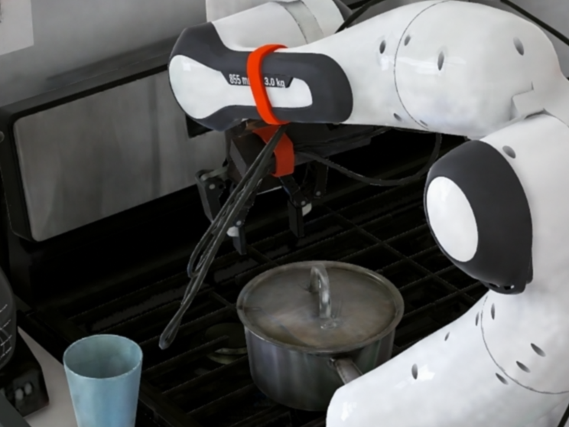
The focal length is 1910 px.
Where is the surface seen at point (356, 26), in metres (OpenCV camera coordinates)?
(0.060, -0.158, 1.618)

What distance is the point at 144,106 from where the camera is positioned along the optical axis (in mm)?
2433

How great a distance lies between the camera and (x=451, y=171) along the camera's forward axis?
1.44m

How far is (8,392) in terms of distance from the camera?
2247mm

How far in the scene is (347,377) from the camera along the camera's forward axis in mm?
2106

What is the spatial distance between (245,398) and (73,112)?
1.378ft

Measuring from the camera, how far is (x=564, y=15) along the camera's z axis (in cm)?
271.0

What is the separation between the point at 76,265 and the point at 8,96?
234mm

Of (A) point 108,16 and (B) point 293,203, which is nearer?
(B) point 293,203

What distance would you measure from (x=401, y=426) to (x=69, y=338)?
0.79 m

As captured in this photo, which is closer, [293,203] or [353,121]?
[353,121]

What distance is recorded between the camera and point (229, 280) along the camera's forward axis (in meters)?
2.58

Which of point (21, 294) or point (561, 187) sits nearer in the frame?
point (561, 187)

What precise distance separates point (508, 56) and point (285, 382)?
797 mm

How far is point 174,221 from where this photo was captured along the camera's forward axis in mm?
2550

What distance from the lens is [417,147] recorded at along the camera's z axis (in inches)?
110.03

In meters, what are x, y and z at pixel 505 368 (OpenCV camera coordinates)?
(0.179, 0.126, 1.549)
